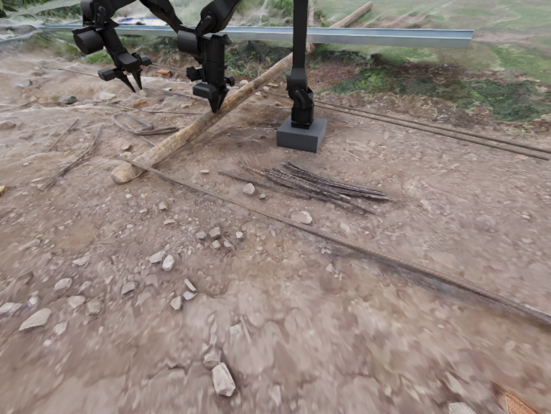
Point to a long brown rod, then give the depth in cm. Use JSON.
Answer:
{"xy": [419, 266], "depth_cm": 39.2}

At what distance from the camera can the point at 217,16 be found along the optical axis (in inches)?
23.53

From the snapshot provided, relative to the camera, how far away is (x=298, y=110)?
0.73 metres

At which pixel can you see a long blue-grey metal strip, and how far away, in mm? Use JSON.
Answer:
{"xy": [433, 35], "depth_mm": 1083}

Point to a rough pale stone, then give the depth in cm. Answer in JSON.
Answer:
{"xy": [224, 386], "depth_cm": 31.9}

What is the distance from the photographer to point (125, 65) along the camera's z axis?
0.80m

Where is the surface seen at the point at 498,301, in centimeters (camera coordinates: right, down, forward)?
(35.7, 15.1, 36.8)

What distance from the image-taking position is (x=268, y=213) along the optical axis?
49.6 centimetres

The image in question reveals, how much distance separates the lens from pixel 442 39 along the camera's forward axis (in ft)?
3.19

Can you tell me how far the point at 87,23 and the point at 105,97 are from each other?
613mm

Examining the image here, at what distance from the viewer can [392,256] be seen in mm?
407

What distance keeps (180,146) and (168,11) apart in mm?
594

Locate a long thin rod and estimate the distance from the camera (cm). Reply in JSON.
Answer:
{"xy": [498, 146], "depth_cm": 72.1}

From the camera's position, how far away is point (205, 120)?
2.685 ft

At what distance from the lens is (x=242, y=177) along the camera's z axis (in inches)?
26.79

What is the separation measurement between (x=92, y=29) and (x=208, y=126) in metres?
0.46

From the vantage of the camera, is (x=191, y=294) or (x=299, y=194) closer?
(x=191, y=294)

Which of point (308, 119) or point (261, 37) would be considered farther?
point (261, 37)

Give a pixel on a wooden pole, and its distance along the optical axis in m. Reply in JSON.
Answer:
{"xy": [151, 157], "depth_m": 0.691}

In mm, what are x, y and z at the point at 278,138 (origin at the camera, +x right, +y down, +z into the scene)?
(11, -231, 776)

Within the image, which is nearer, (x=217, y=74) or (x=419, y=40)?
(x=217, y=74)

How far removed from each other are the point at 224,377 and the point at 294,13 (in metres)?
0.78
